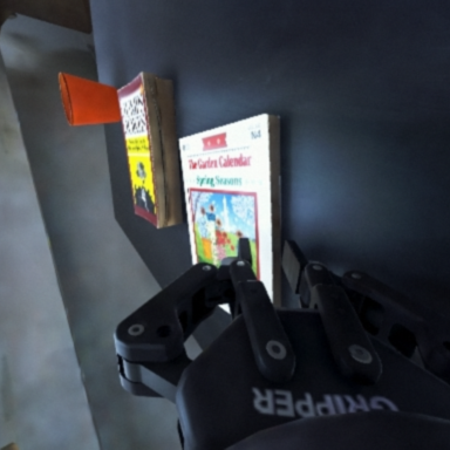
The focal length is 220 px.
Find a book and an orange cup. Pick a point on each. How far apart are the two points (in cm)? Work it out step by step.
Book: at (140, 133), depth ≈ 28.8 cm
Orange cup: at (84, 110), depth ≈ 36.1 cm
Difference across the image ≈ 13.4 cm
Depth difference = 36.1 - 28.8 = 7.3 cm
Straight-line distance = sqrt(difference across the image^2 + depth difference^2) = sqrt(13.4^2 + 7.3^2) = 15.3 cm
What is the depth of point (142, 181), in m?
0.320
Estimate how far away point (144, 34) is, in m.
0.285
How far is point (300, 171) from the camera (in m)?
0.156
